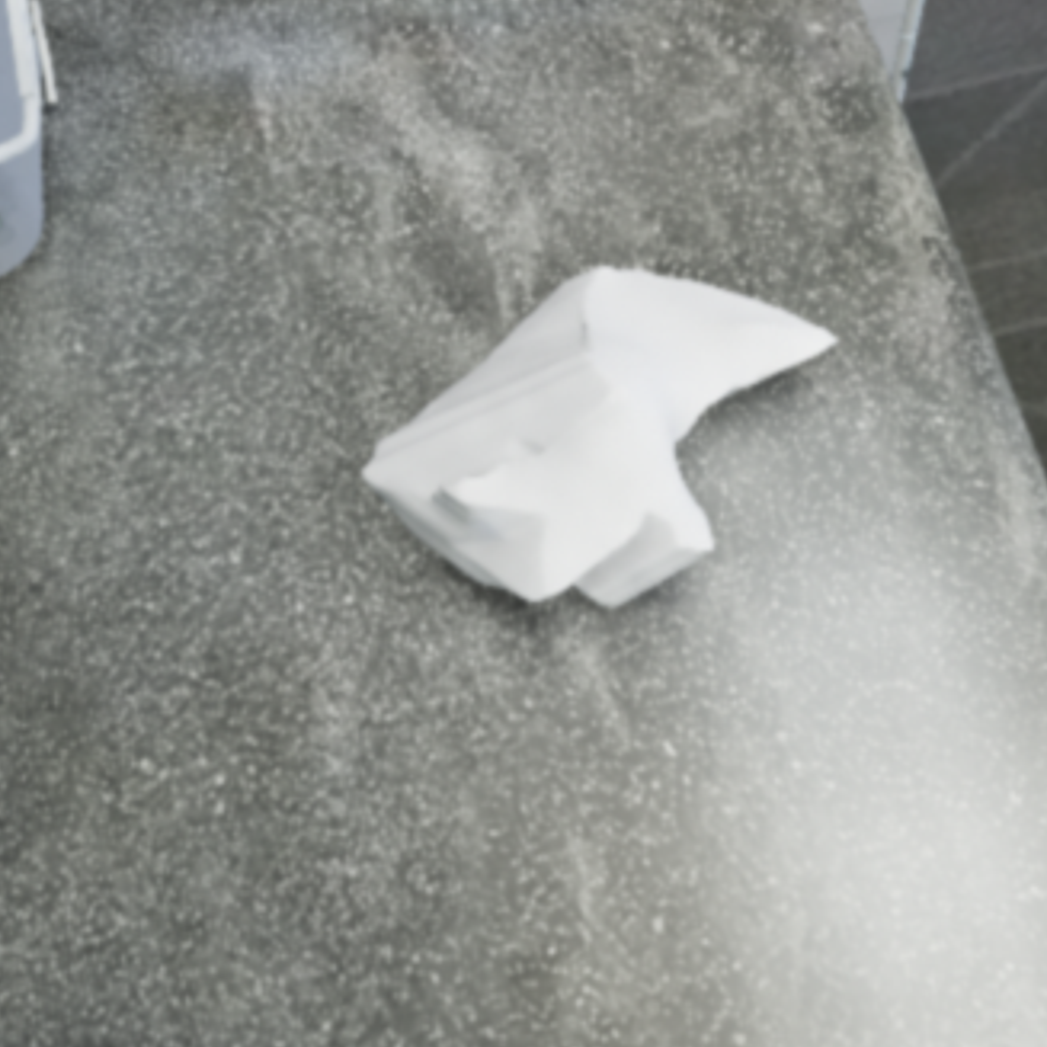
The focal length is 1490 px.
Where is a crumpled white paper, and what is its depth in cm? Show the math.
Pixel: (584, 401)
Edge pixels: (461, 569), (765, 304)
Span in pixels = √((765 - 461)² + (569 - 304)²) = 403 px
Real span ≈ 16.6 cm
Depth = focal length · real span / span in pixels = 1490 · 16.6 / 403 = 61.4 cm
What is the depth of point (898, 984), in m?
0.533
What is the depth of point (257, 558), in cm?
62.5
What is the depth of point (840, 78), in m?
0.704
